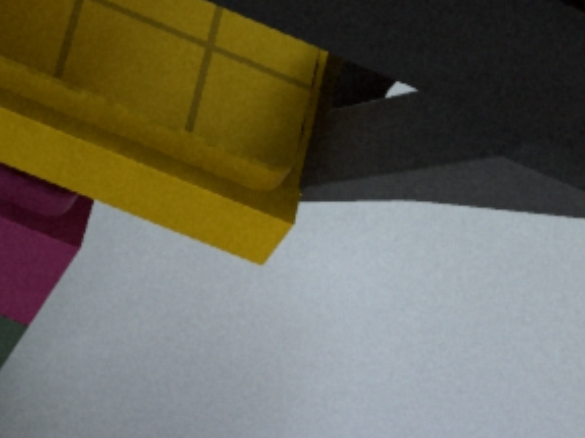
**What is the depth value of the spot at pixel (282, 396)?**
428 mm.

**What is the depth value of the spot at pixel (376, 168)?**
314 mm.

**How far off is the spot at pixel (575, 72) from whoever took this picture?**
270 mm.

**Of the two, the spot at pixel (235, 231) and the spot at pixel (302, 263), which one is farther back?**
The spot at pixel (302, 263).

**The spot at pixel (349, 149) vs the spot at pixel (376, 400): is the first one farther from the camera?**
No.

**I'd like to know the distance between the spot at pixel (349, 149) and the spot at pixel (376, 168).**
12 mm.

